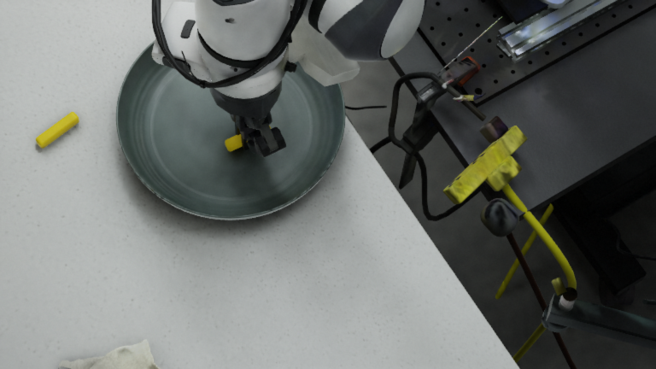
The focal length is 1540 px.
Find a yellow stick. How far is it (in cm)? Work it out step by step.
Pixel: (58, 128)
Edge pixels: (38, 144), (77, 115)
Size in pixels = √((77 - 38)² + (144 - 115)²) = 49 px
Real size ≈ 5.3 cm
Depth = focal length · real size / size in pixels = 1540 · 5.3 / 49 = 166.6 cm
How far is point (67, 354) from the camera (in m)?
1.589
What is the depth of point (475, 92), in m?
1.840
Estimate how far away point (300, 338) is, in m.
1.605
